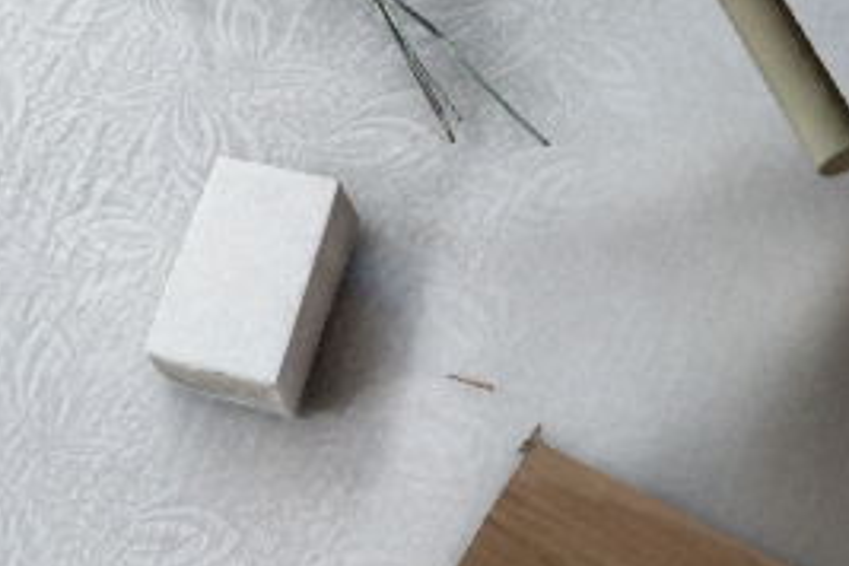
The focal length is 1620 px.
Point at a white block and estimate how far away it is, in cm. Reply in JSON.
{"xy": [249, 325], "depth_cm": 68.8}
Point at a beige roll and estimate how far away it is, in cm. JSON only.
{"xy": [821, 103], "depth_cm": 64.9}
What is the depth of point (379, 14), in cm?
76.2
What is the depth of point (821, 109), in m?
0.648
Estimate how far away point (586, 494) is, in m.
0.655
